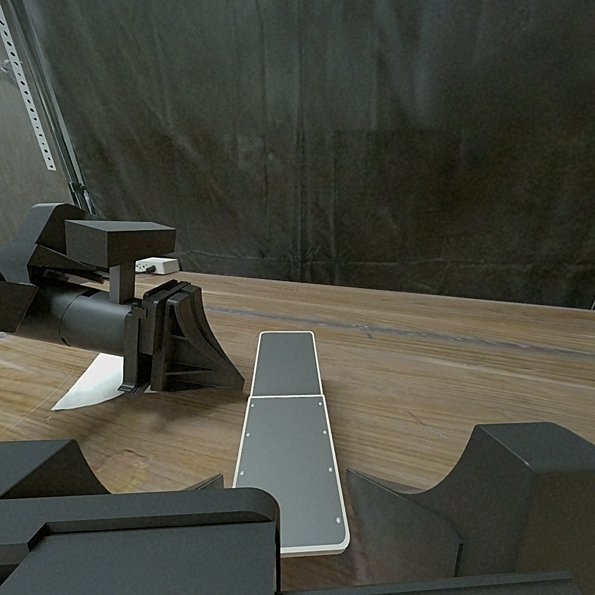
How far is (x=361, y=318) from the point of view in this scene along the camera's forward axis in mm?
452

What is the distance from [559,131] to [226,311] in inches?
33.47

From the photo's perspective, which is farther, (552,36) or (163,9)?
(163,9)

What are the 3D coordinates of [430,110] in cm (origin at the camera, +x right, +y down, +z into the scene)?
(31.6, -44.2, 49.6)

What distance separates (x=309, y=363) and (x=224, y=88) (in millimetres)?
749

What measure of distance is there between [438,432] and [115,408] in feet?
1.127

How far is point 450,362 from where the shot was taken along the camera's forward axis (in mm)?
318

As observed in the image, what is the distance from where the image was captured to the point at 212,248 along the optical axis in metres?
0.733

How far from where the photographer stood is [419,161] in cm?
53.2

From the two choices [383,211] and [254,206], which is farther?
[254,206]

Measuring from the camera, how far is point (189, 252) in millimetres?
765

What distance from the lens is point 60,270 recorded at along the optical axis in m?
0.188

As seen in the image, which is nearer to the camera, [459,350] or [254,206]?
[459,350]

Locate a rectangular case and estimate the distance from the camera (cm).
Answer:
(268, 458), 13.1 cm

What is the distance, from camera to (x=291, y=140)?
0.570m

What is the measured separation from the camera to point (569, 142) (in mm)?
473

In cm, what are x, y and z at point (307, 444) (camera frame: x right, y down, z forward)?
(0.6, 9.7, 13.8)

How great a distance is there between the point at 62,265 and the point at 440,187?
72.3 centimetres
